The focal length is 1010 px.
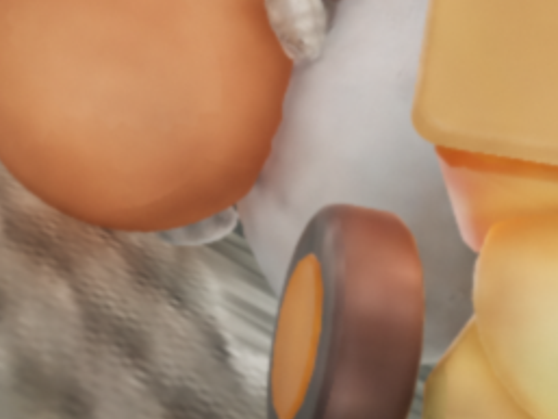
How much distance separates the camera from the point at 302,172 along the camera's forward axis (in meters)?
0.235

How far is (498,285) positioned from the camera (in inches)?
4.85

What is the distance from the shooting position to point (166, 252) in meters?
0.284

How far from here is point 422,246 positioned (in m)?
0.221

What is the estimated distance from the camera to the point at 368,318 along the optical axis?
5.02 inches

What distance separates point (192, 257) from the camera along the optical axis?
0.945 feet

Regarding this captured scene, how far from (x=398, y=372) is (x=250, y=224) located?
0.458 feet

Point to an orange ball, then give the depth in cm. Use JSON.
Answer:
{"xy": [185, 98], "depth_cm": 22.4}

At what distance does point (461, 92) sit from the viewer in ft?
0.334

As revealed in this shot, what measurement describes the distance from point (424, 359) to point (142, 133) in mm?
84

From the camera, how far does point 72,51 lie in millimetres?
221

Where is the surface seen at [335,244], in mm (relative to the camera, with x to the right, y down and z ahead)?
(8, 5, 135)

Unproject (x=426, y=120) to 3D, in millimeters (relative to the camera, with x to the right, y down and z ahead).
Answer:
(15, -9, 100)

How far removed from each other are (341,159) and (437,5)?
0.120 meters
